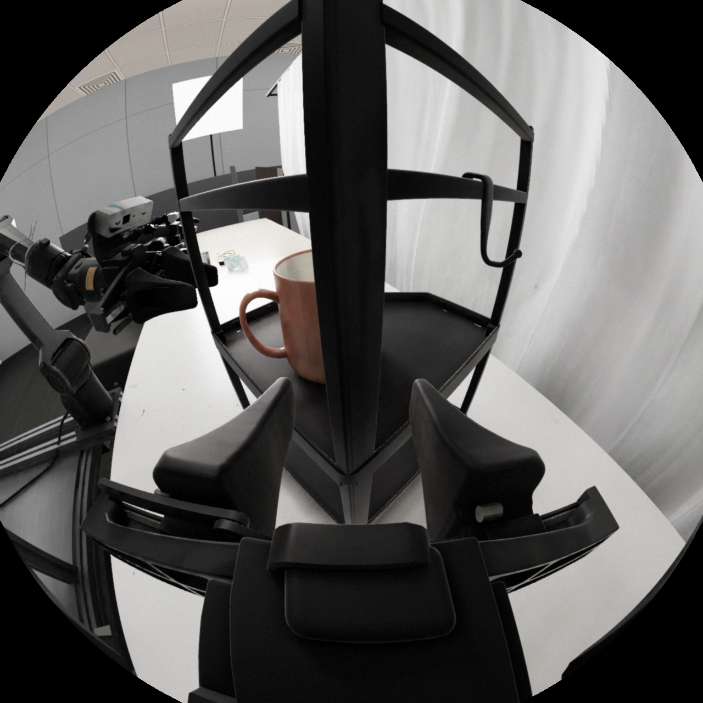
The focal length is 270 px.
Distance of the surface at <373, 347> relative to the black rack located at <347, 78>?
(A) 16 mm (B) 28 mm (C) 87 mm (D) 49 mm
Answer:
C
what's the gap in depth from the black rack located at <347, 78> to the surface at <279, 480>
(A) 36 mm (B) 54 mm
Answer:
B
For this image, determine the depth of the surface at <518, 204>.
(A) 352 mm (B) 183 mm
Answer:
B
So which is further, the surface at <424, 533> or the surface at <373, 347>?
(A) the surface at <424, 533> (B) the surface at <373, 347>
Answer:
B
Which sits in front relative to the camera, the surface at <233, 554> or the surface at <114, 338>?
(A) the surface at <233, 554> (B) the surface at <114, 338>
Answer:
A
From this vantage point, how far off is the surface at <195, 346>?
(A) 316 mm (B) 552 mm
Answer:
B
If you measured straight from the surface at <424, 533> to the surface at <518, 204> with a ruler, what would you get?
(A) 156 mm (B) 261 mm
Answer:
B
